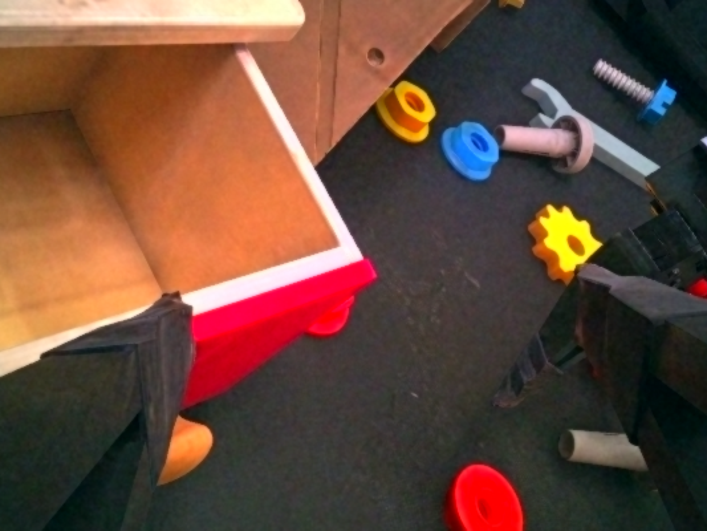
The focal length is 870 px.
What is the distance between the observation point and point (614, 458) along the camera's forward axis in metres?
0.394

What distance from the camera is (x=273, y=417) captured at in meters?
0.317

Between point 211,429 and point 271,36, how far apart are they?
0.438 ft

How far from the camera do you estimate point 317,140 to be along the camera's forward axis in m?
0.352

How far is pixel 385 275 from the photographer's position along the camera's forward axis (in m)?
0.392

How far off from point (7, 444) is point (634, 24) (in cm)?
67.8

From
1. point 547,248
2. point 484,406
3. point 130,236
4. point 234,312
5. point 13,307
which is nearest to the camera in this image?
point 234,312

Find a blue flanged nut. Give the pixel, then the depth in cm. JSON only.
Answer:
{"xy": [482, 151], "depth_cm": 46.6}

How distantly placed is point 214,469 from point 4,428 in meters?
0.205

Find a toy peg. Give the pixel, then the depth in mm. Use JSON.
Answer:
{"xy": [568, 134], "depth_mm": 510}

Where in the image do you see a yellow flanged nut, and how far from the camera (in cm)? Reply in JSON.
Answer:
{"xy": [415, 105], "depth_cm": 46.2}

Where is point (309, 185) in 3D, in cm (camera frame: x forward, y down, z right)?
(24.2, -2.2, -1.2)

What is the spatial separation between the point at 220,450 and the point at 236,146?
10.6cm

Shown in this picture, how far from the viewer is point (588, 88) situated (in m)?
0.619

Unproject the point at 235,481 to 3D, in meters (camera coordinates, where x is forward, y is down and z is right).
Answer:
(0.294, 0.073, -0.040)

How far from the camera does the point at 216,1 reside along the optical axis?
238mm

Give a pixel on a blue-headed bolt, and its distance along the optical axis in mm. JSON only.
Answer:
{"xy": [665, 94], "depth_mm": 616}

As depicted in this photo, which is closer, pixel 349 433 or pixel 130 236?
pixel 130 236

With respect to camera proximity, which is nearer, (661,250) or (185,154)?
(185,154)

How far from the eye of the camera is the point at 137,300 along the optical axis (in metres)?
0.295

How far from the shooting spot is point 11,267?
10.77 inches
